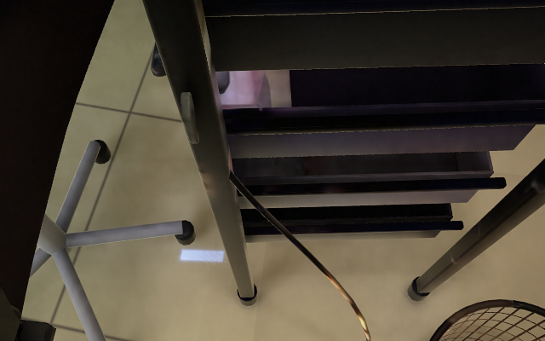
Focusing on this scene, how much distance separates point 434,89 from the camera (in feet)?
1.991

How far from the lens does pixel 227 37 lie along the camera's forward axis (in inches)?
15.36

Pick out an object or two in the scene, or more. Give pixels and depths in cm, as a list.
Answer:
- mesh waste basket [439, 330]: 78.9 cm

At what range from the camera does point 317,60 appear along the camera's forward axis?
41.9cm

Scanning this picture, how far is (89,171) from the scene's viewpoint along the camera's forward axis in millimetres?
1145

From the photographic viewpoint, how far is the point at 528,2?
341mm

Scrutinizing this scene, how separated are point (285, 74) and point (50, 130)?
8.84 inches

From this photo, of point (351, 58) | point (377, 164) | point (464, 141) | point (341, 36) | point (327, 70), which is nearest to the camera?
point (341, 36)

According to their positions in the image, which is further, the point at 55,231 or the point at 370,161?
the point at 55,231

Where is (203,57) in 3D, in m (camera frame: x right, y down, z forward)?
(-0.043, -0.070, 0.339)

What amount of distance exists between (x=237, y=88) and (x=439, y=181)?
0.272 m

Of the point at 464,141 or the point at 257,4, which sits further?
the point at 464,141

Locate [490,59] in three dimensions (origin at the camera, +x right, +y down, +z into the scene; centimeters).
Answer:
(17.0, -8.7, 42.4)

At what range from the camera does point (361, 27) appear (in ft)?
1.261

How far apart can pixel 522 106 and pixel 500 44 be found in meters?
0.106

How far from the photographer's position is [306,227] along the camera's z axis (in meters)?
0.773

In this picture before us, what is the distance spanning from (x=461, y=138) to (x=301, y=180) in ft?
0.606

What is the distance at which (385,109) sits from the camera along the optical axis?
19.26 inches
